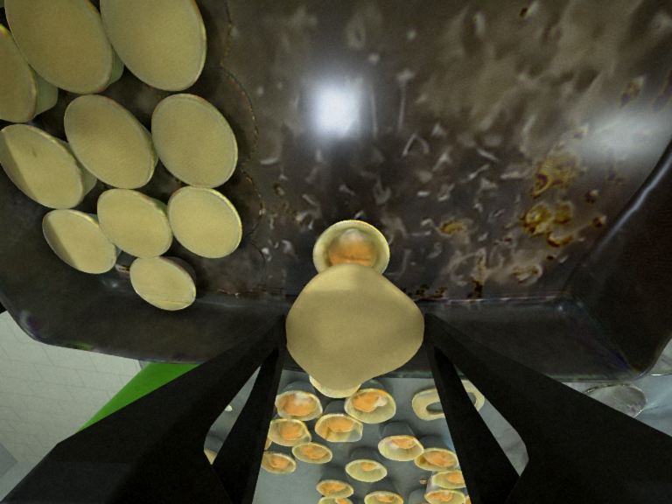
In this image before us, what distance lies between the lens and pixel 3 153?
5.58 inches

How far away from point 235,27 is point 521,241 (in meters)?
0.234

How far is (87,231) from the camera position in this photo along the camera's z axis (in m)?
0.161

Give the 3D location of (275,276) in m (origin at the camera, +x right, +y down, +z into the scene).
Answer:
(-0.053, 0.022, 0.195)

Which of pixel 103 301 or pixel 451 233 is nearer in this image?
pixel 451 233

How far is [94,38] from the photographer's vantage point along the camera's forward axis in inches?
4.57

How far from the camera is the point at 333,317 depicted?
10.7 cm

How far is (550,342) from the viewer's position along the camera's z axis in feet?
0.559

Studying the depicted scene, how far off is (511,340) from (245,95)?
10.10 inches

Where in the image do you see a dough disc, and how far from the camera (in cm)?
(344, 301), 10.3 cm

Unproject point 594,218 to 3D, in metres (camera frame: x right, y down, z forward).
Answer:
(0.183, -0.024, 0.160)

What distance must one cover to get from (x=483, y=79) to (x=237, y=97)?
14.7 cm

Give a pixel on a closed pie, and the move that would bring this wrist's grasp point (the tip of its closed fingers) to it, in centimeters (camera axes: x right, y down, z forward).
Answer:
(87, 248), offset (-19.3, -3.8, 5.5)

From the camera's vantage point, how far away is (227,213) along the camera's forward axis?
15.2cm

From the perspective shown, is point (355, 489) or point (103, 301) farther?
point (355, 489)

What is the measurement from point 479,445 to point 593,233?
0.602 feet

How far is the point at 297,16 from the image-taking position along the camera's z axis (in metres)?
0.123

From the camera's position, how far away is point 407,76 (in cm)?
13.2

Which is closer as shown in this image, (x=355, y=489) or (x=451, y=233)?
(x=451, y=233)
